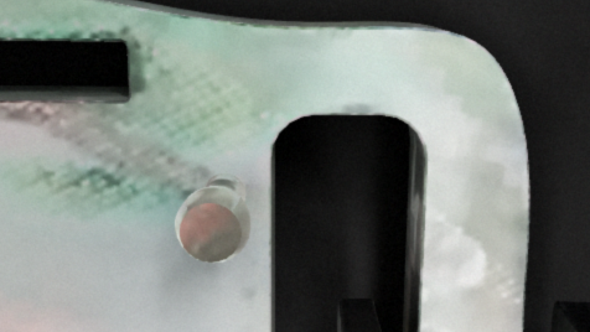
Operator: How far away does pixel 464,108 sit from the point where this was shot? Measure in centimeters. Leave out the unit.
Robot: 14.5
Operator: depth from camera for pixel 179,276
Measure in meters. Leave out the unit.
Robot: 0.153
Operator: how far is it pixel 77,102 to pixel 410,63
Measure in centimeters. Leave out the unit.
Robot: 5.9
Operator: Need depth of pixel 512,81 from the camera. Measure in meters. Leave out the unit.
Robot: 0.166
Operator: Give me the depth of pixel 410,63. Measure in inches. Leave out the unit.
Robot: 5.7
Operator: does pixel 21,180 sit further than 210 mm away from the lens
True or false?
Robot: False.
